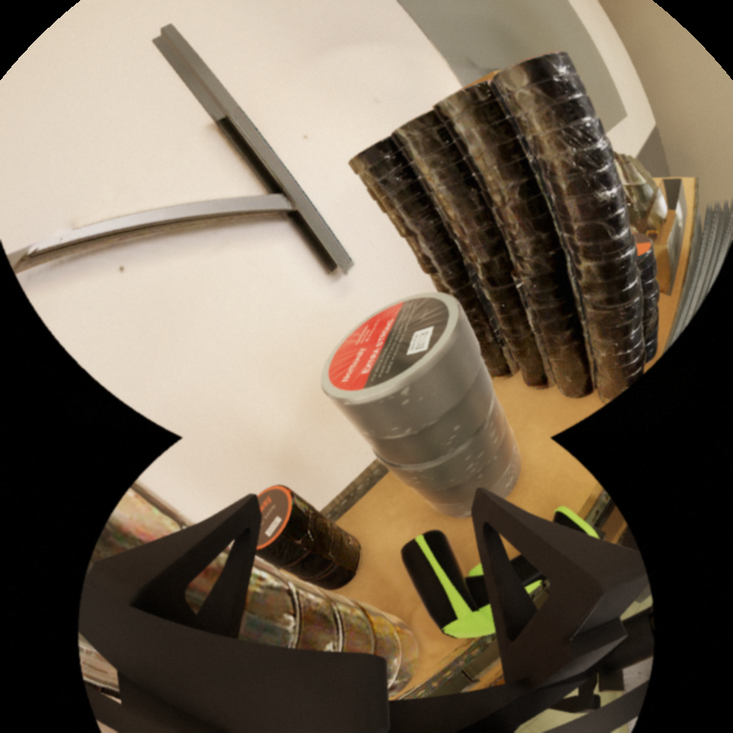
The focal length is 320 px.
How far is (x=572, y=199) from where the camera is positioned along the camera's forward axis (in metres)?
0.202

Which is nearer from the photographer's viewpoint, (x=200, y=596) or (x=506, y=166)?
(x=200, y=596)

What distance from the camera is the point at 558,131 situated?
0.163m

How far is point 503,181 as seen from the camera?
0.781ft

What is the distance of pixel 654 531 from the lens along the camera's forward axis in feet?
0.032

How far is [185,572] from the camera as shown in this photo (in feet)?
0.202

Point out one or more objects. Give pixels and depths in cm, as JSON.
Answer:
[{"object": "black tape roll", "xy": [353, 551], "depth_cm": 39.3}, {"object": "grey duct tape roll", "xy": [395, 343], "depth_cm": 27.8}]

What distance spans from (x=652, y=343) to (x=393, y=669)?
1.694 ft

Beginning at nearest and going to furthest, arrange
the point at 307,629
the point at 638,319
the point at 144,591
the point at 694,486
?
the point at 694,486
the point at 144,591
the point at 307,629
the point at 638,319

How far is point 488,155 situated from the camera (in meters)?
0.226

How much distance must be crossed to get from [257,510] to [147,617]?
0.079 m

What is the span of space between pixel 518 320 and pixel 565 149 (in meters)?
0.232

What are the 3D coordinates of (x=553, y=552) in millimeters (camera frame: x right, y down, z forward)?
(46, 46, 61)

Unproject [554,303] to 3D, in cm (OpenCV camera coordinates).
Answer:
(20.8, -7.0, 30.7)

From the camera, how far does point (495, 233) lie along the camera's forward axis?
1.005ft

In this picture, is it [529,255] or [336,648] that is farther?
[529,255]

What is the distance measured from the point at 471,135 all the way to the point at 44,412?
1.029 ft

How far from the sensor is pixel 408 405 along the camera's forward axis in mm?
240
